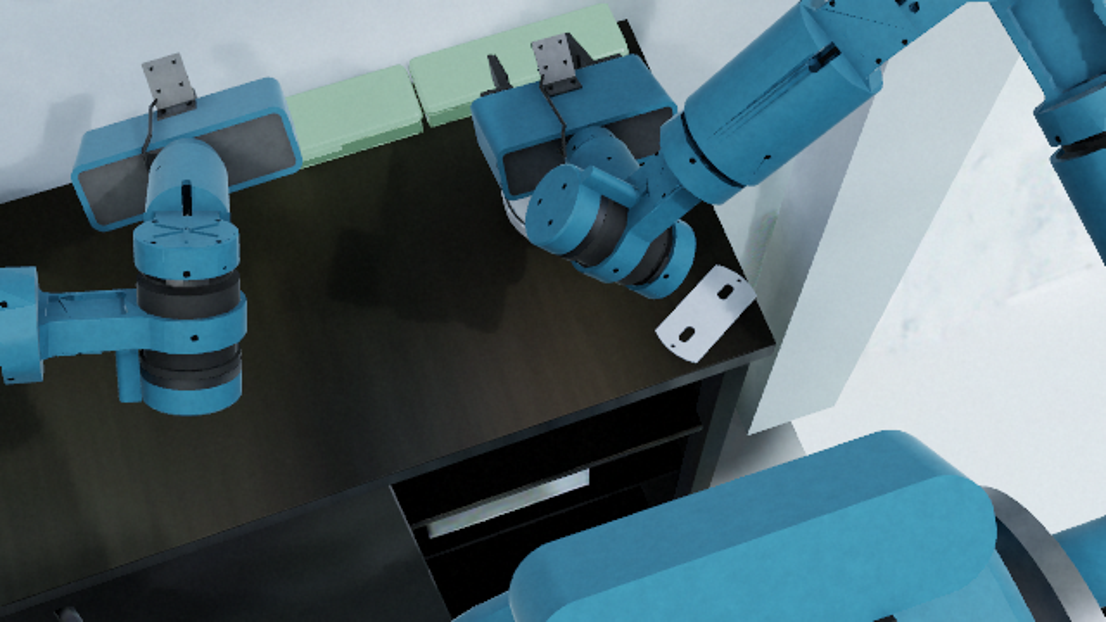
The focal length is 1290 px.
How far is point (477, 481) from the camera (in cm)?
126.5
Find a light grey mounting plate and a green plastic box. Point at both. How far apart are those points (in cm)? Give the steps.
Light grey mounting plate: pixel (695, 306), depth ≈ 105.4 cm
Green plastic box: pixel (317, 121), depth ≈ 110.1 cm
Gap in the image plane ≈ 35.4 cm
Depth gap = 110.1 - 105.4 = 4.7 cm
Straight-line distance = √(gap in the image plane² + depth gap²) = √(35.4² + 4.7²) = 35.7 cm
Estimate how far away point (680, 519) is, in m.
0.423
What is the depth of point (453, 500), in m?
1.258
